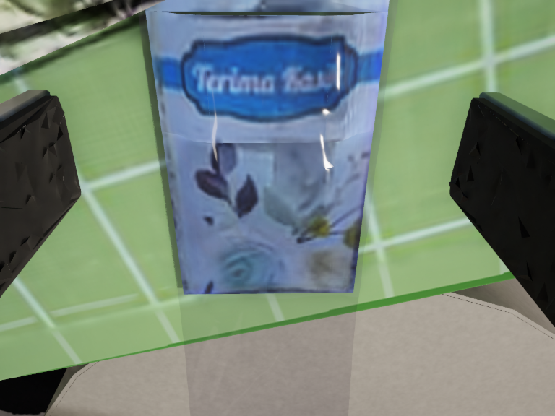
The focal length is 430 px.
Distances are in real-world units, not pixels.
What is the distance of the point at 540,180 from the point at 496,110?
19 mm

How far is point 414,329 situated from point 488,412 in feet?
0.387

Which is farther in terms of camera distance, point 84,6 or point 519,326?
point 519,326

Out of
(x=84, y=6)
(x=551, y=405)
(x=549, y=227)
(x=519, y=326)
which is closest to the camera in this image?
(x=549, y=227)

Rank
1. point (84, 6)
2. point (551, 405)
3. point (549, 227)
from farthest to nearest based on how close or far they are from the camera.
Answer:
point (551, 405) > point (84, 6) > point (549, 227)

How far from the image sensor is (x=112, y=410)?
12.83 inches

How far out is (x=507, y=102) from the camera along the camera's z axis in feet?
0.262

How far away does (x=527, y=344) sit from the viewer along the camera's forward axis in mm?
300

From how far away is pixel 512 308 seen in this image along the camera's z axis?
28.4cm

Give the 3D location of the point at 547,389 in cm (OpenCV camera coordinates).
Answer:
(20.6, 13.9, 32.5)

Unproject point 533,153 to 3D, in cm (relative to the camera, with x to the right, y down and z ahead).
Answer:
(3.9, -0.8, 6.6)

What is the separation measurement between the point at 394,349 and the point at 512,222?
9.90 inches

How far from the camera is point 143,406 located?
32.5cm

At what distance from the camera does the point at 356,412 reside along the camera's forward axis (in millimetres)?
333

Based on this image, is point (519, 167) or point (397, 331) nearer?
point (519, 167)

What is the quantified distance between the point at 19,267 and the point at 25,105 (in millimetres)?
29

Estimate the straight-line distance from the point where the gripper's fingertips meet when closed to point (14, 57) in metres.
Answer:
0.071

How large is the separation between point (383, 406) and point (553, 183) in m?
0.316

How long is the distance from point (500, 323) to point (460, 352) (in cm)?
3.4

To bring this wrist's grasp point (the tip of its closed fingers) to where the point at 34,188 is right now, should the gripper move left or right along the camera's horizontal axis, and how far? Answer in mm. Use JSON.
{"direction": "left", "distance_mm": 41}

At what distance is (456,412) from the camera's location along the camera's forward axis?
336 mm

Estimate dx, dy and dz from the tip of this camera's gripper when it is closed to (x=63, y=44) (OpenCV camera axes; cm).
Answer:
(-5.1, -2.8, 1.6)

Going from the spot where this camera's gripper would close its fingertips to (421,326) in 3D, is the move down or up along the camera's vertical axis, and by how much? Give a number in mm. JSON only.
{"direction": "down", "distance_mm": 93}

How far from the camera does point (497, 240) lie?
0.247ft

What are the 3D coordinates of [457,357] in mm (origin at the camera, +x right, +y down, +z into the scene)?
(128, 107, 305)

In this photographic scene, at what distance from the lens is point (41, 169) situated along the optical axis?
0.077m
